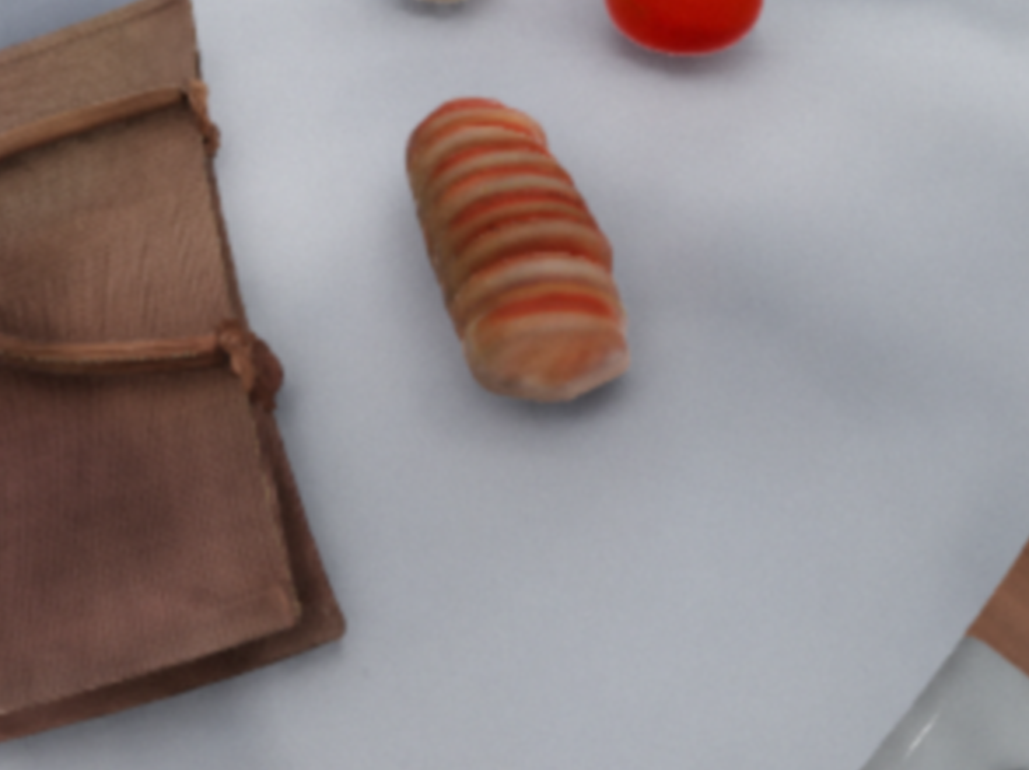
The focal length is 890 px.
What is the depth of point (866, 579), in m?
0.270
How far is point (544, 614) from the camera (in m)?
0.259
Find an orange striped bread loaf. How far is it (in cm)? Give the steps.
Position in the image: (509, 201)
Edges: (434, 274), (596, 220)
Size in pixels = √((596 - 434)² + (274 - 220)²) = 171 px
True size ≈ 6.1 cm
Depth = focal length · true size / size in pixels = 890 · 6.1 / 171 = 31.7 cm
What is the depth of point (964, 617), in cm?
26.1
